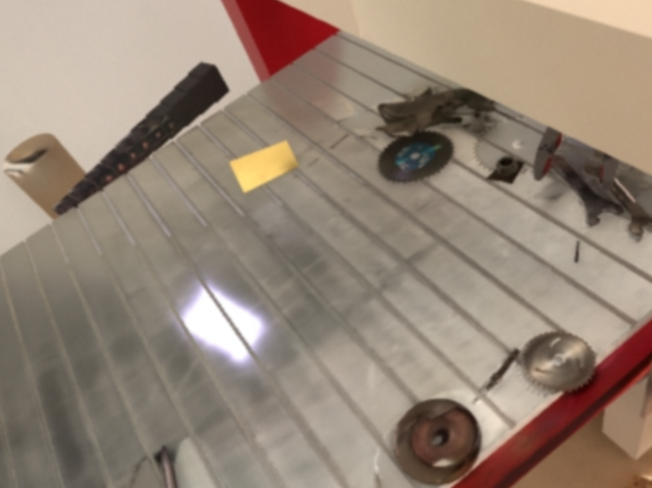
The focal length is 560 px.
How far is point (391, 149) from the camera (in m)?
1.383
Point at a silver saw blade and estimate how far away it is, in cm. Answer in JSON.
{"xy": [547, 376], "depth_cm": 91.9}
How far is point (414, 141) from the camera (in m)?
1.376
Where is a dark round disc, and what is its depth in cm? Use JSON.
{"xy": [401, 445], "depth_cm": 91.4}
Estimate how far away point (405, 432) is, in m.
0.925
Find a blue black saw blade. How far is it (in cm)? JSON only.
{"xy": [388, 165], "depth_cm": 135.1}
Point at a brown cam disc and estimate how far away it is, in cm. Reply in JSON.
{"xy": [457, 418], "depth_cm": 89.9}
